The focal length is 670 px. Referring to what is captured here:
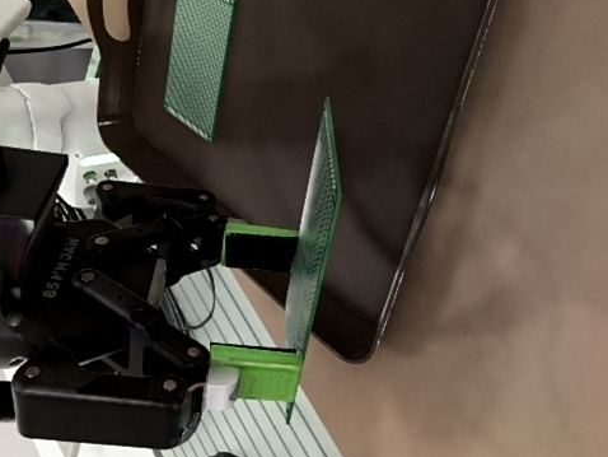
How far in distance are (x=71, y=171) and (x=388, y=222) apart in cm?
59.2

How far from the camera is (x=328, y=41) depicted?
1.465 feet

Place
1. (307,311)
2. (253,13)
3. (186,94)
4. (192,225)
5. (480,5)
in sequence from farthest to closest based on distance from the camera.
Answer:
(186,94)
(253,13)
(480,5)
(192,225)
(307,311)

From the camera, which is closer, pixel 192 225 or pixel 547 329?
pixel 192 225

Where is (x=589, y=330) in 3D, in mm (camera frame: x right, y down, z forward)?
(149, 53, 343)

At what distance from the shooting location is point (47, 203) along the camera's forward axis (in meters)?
0.26

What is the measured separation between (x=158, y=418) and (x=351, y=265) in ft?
0.81

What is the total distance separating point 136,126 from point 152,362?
42.9 centimetres

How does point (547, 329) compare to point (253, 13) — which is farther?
point (253, 13)

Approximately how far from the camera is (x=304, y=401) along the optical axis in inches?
29.90

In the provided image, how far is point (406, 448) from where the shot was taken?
457 mm

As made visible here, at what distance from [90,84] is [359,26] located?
0.59 metres

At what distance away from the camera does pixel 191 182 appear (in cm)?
59.7

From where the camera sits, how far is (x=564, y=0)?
0.33 metres

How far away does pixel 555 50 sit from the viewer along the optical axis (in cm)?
33.4

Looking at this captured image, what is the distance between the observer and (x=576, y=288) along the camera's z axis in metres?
0.34

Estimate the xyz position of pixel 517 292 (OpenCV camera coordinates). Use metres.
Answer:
(0.120, 0.036, 0.372)

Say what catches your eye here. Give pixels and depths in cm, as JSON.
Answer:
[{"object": "green pcb", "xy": [188, 51], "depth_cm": 56.8}]
